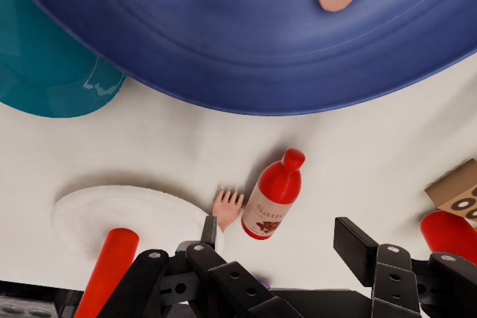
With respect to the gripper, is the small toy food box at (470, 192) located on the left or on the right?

I'm going with right.

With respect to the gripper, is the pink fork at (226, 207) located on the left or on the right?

I'm going with left.

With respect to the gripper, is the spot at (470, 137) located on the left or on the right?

I'm going with right.

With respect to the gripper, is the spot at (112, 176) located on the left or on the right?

I'm going with left.

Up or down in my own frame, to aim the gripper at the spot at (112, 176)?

In the gripper's frame, pointing straight at the spot at (112, 176) requires the gripper to move up.

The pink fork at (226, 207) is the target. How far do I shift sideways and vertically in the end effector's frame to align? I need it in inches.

Go 1.2 inches to the left and 0.8 inches down.

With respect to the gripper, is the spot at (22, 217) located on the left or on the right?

I'm going with left.

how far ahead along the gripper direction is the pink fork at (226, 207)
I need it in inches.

Around 3.0 inches to go.

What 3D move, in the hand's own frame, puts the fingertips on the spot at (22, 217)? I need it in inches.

The TCP reaches the spot at (22, 217) after a tool-frame translation of 10.0 inches to the left, 1.7 inches down and 3.8 inches forward.

